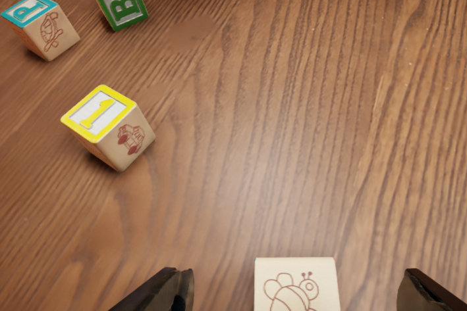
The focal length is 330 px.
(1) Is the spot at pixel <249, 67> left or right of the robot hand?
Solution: For the spot at pixel <249, 67>, it's left.
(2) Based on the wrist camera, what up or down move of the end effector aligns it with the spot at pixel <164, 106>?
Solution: Approximately 1.6 cm up.
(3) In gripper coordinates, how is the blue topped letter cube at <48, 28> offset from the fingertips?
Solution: 16.5 cm to the left, 6.1 cm up and 16.4 cm forward from the fingertips.
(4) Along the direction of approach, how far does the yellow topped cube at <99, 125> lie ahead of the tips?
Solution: 8.2 cm from the fingertips.
